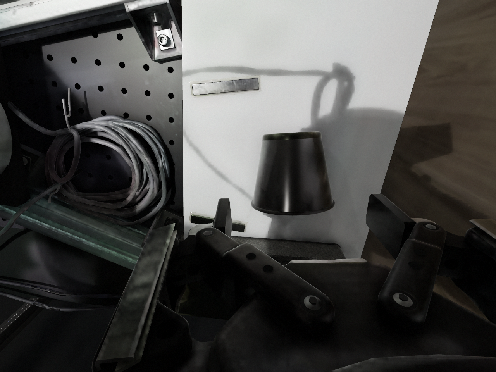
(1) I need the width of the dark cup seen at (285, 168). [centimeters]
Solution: I'd estimate 5.7 cm.
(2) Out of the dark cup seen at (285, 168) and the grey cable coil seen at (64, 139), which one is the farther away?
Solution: The grey cable coil is more distant.
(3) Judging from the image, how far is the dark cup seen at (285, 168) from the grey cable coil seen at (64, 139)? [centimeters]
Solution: Roughly 24.2 cm.
